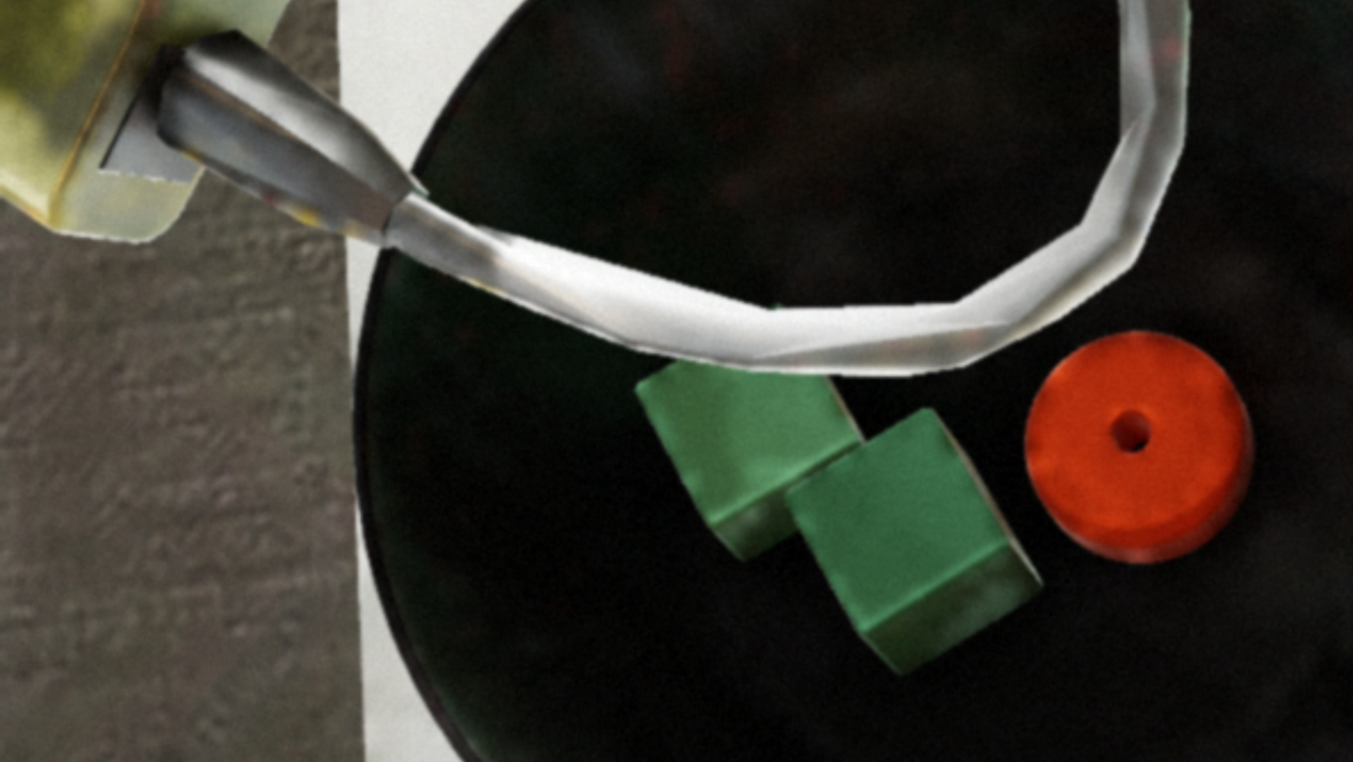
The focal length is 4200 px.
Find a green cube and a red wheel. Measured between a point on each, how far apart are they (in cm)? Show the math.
Green cube: at (890, 544), depth ≈ 60.4 cm
Red wheel: at (1123, 411), depth ≈ 61.4 cm
Offset across the image ≈ 3.9 cm
Depth offset = 61.4 − 60.4 = 1.0 cm
Total distance = √(offset across the image² + depth offset²) = √(3.9² + 1.0²) = 4.0 cm
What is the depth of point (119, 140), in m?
0.375
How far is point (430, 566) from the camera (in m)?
0.598
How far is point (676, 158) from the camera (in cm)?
64.4
